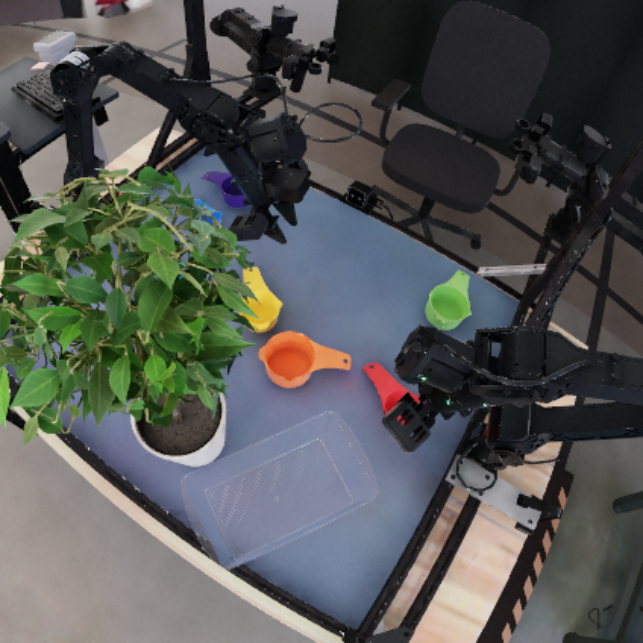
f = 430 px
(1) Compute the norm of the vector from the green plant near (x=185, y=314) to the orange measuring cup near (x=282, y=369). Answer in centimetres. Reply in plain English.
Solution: ~44.4 centimeters
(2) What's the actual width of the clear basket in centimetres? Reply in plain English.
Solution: Approximately 14.0 centimeters.
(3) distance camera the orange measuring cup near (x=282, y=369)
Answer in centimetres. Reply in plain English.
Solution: Somewhere near 72.7 centimeters.
